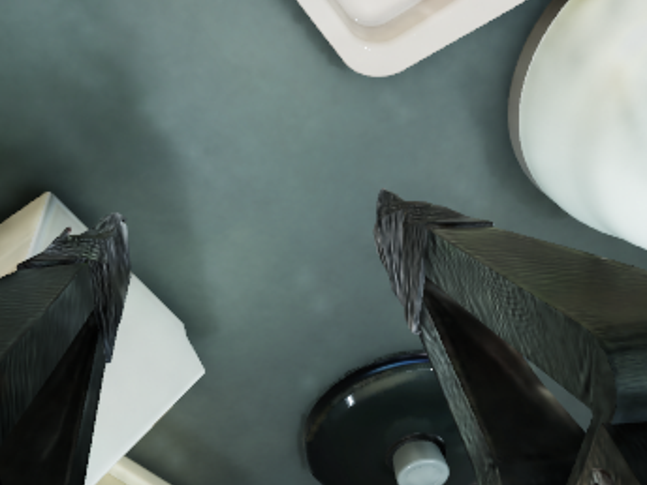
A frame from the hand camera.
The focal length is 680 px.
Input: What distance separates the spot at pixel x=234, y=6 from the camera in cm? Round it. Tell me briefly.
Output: Somewhere near 24 centimeters.
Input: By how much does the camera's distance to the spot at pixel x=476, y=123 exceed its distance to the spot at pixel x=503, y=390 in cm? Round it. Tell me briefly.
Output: 16 centimeters farther.
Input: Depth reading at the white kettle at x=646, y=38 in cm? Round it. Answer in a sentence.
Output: I'd estimate 22 centimeters.
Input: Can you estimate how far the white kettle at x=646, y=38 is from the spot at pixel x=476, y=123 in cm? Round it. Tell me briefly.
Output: About 7 centimeters apart.
